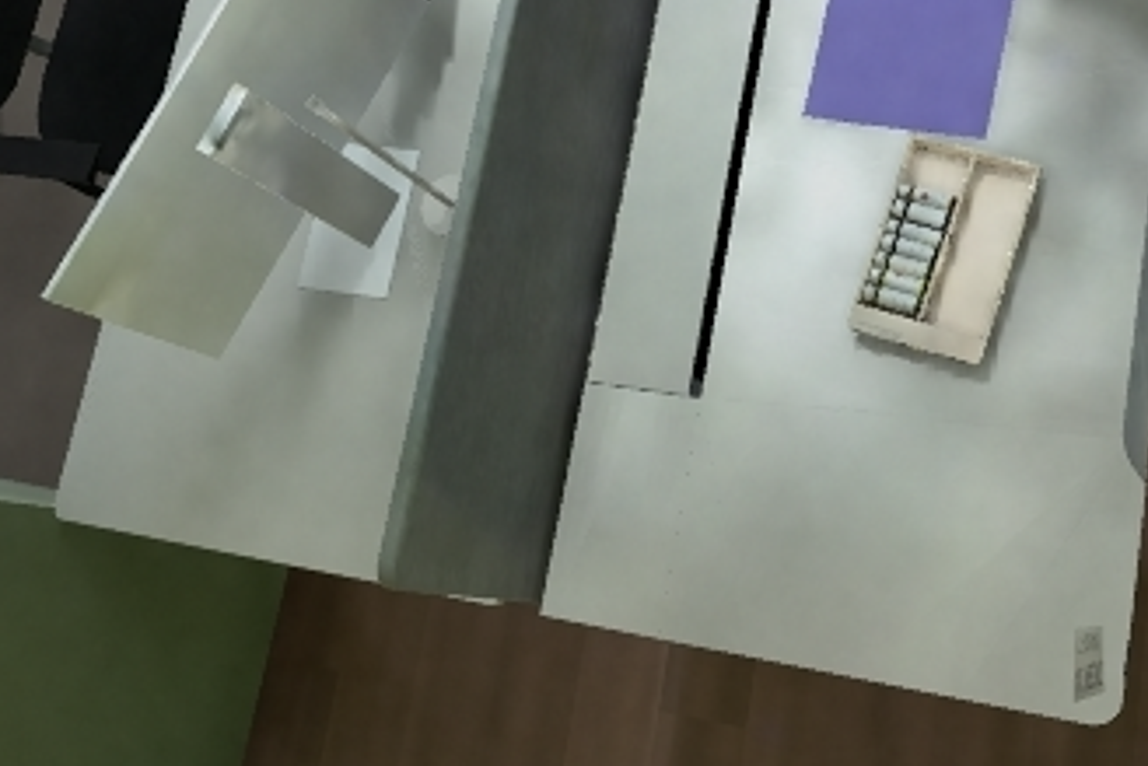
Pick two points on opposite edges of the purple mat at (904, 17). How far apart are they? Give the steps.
Actual size ≈ 25.5 cm
Edges: (829, 2), (1004, 37)
Size in the image = √((1004 - 829)² + (37 - 2)²) = 178 px
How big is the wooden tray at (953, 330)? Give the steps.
Actual size ≈ 28.3 cm
Edges: (912, 345), (977, 150)
Size in the image = √((977 - 912)² + (345 - 150)²) = 206 px
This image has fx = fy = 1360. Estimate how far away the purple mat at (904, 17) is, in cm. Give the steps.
Distance = focal length · actual size / size in the image = 1360 · 25.5 / 178 = 194.8 cm
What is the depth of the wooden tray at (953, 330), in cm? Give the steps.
Distance = focal length · actual size / size in the image = 1360 · 28.3 / 206 = 186.8 cm
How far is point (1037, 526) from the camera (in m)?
1.733
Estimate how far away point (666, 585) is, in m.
1.843
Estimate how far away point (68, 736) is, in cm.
222.4
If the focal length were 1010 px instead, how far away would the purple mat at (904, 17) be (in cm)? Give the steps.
Distance = focal length · actual size / size in the image = 1010 · 25.5 / 178 = 144.7 cm
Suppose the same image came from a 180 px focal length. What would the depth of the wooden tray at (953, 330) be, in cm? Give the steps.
Distance = focal length · actual size / size in the image = 180 · 28.3 / 206 = 24.7 cm
